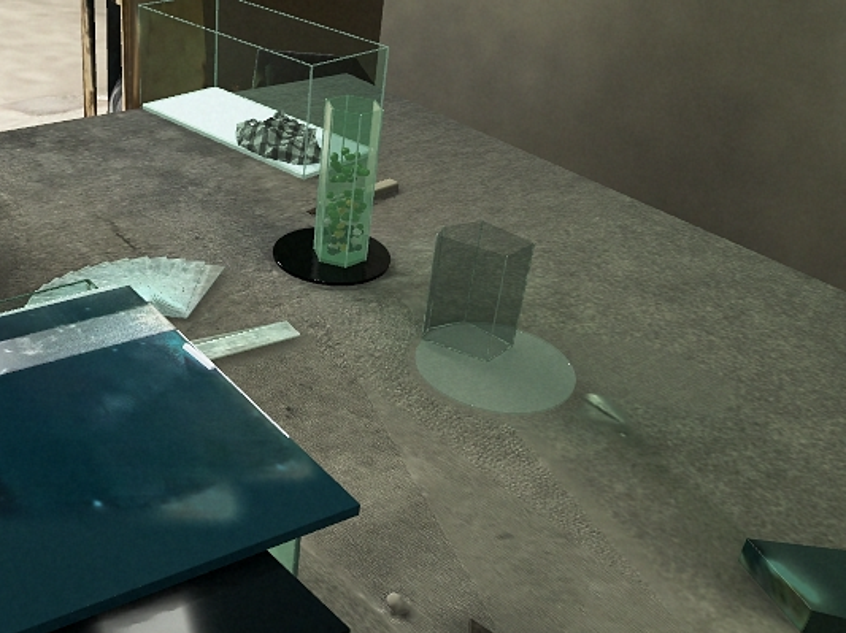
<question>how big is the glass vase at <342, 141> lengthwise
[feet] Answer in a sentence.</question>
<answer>It's 0.8 ft long.</answer>
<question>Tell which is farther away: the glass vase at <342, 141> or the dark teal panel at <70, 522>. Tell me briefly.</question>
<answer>Probably the glass vase.</answer>
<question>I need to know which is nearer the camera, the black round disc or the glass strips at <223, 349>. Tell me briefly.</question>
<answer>The glass strips, it seems.</answer>
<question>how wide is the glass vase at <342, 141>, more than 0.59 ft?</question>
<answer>No</answer>
